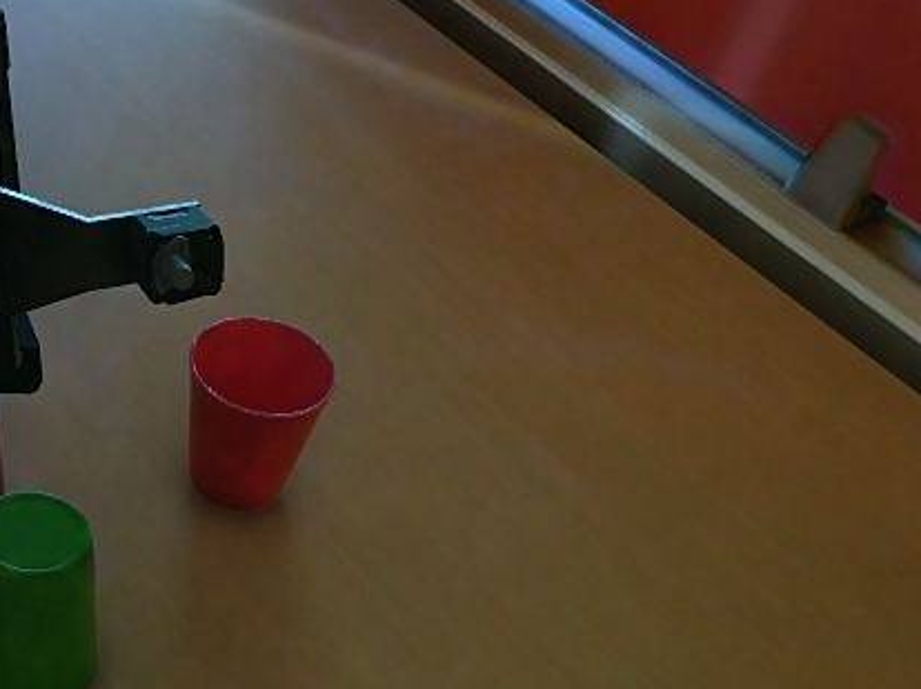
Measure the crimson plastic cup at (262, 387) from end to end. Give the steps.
True size ≈ 10.0 cm
Opposite edges: (262, 318), (262, 506)
Size in pixels = 506 - 318 = 188 px
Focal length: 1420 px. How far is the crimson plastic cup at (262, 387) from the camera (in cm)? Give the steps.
Depth = focal length × true size / size in pixels = 1420 × 10.0 / 188 = 75.5 cm
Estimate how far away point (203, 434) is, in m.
0.72
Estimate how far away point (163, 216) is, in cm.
47.3
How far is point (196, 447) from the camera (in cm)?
73.7
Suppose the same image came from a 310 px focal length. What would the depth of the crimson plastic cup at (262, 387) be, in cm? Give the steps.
Depth = focal length × true size / size in pixels = 310 × 10.0 / 188 = 16.5 cm
